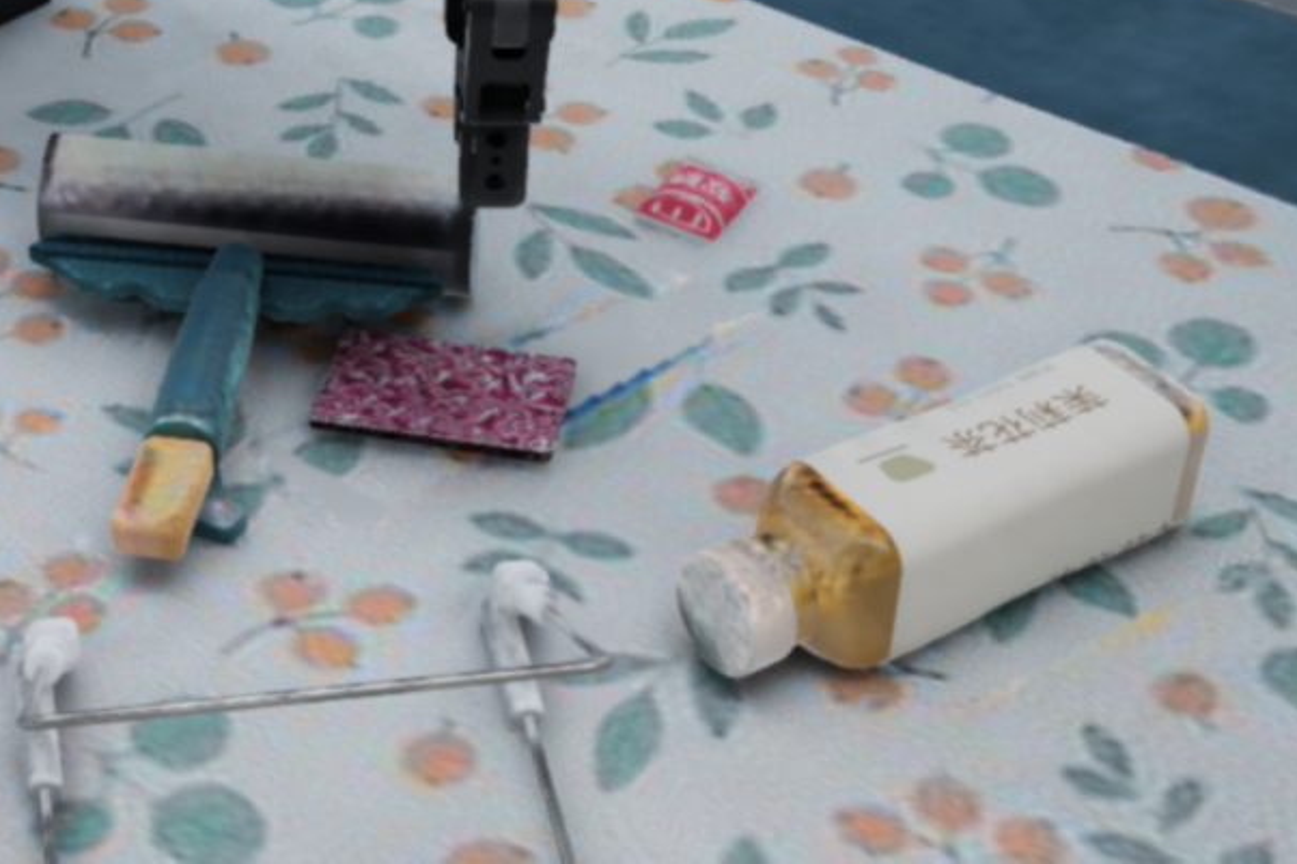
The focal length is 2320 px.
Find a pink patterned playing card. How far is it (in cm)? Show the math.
Location: (436, 393)
Edges: (327, 372), (564, 406)
Span in pixels = √((564 − 327)² + (406 − 372)²) = 239 px
Physical span ≈ 8.6 cm
Depth = focal length × physical span ÷ span in pixels = 2320 × 8.6 ÷ 239 = 83.5 cm
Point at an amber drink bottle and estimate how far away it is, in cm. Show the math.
Location: (1005, 498)
Edges: (947, 405), (1027, 591)
Span in pixels = √((1027 − 947)² + (591 − 405)²) = 202 px
Physical span ≈ 6.6 cm
Depth = focal length × physical span ÷ span in pixels = 2320 × 6.6 ÷ 202 = 75.8 cm
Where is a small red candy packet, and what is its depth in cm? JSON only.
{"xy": [716, 199], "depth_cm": 94.6}
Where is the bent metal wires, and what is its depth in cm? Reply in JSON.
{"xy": [39, 772], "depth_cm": 67.0}
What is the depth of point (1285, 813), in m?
0.691
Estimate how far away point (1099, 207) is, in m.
0.970
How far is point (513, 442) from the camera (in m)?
0.808
